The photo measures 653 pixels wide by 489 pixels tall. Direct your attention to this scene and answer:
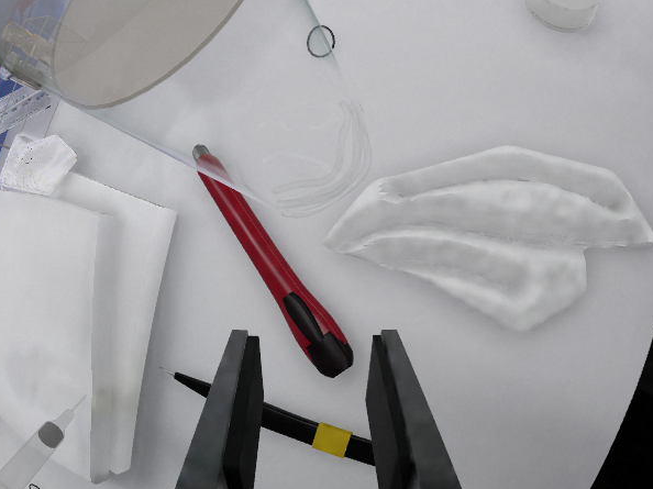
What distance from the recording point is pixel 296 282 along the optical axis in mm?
170

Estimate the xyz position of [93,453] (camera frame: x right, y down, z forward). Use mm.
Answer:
(-118, 109, 167)

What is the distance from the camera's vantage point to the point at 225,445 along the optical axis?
6.9 cm

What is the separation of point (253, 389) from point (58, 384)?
0.159 metres

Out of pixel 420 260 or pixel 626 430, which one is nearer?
pixel 420 260

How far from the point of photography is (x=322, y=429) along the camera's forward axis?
163 millimetres

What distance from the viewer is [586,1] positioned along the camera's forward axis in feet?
0.455

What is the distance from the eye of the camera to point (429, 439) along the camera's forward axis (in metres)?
0.070

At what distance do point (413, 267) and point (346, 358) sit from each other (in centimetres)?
4.5

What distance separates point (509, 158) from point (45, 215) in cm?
23.6

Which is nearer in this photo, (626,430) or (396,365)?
(396,365)

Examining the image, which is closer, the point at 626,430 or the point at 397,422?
the point at 397,422

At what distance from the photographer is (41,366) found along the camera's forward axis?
0.181 metres

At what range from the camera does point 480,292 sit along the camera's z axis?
145mm

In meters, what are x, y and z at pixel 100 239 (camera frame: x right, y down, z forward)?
(-0.111, -0.002, 0.179)

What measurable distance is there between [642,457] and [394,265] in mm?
502

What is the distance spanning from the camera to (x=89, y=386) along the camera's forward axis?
0.170 metres
